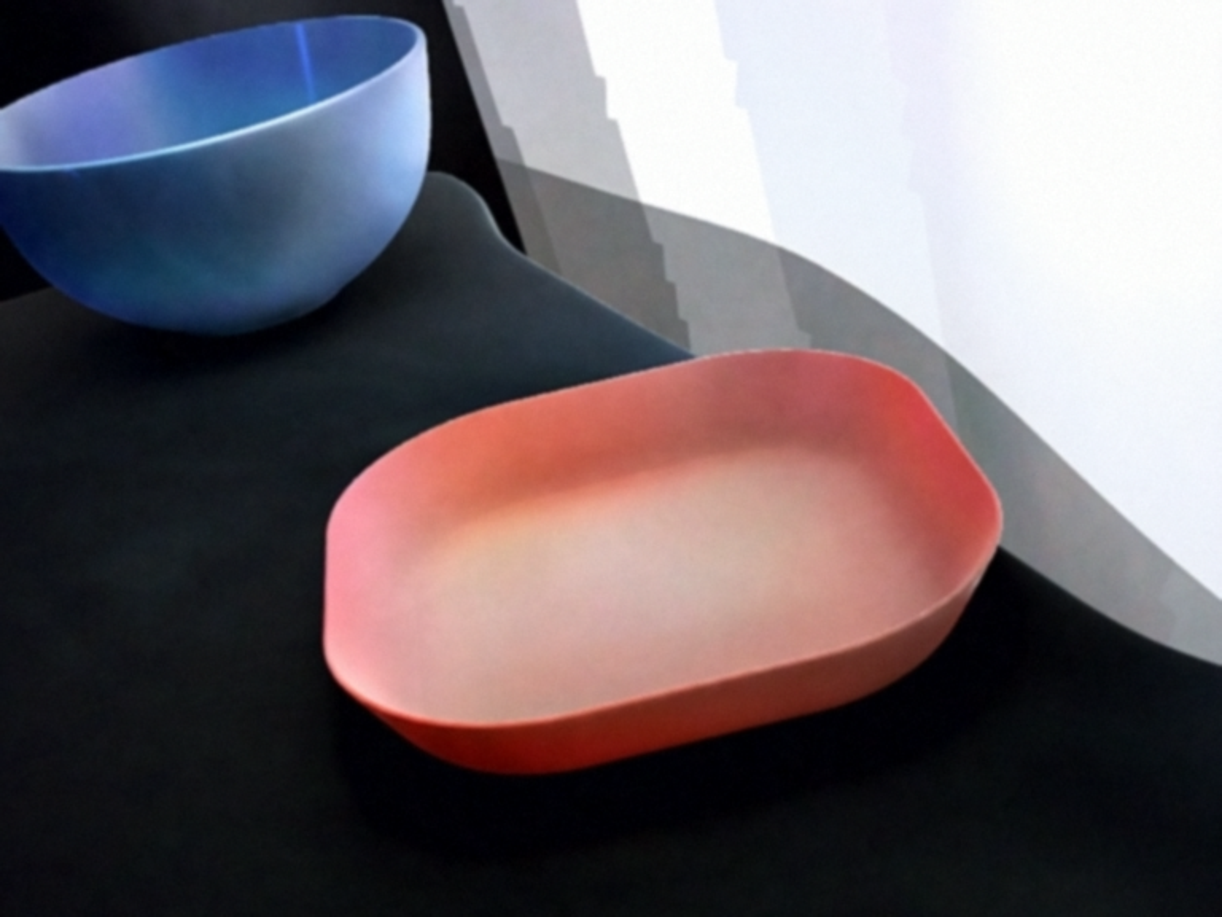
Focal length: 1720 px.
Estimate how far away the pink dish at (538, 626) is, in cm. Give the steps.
Real span ~ 13.6 cm
Edges: (323, 638), (987, 479)
Span in the image = sqrt((987 - 323)**2 + (638 - 479)**2) = 683 px
Depth = focal length * real span / span in the image = 1720 * 13.6 / 683 = 34.2 cm
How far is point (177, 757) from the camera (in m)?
0.346
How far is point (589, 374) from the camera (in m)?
0.472
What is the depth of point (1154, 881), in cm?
26.3
